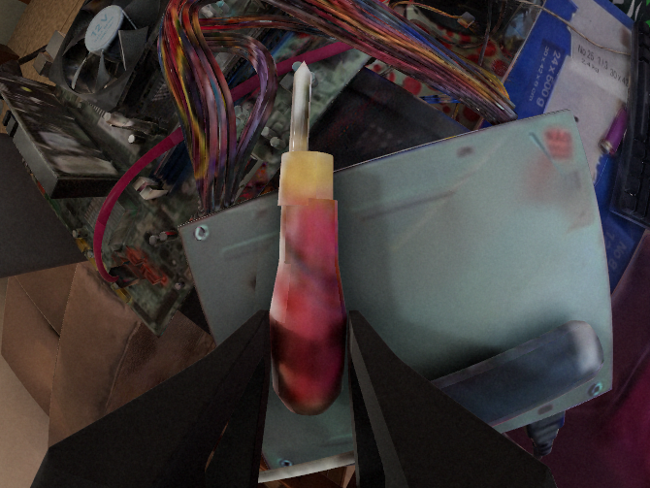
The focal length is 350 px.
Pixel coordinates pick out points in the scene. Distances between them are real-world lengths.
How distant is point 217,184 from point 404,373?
0.08 meters

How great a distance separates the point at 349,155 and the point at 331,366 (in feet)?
0.42

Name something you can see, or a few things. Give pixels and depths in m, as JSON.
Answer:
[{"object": "dark grey bar", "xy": [523, 374], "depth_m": 0.085}]

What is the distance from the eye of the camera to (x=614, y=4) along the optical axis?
30.6 centimetres

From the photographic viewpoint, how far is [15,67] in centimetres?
18.2

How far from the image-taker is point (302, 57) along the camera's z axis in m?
0.17

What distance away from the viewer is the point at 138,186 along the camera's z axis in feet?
0.61

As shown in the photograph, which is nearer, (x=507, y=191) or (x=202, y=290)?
(x=507, y=191)

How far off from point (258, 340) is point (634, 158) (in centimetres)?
46.8

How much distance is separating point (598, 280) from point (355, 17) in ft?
0.41

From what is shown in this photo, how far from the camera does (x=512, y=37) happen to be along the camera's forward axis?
471 mm

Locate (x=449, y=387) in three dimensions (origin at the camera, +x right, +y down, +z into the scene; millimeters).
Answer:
(38, 43, 94)

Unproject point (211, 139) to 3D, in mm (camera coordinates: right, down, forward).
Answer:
(-31, -29, 89)

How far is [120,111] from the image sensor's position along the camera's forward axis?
15.6 cm

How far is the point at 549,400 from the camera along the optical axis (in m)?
0.08

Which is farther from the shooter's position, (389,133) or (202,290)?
(389,133)

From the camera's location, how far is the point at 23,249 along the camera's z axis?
0.29 metres
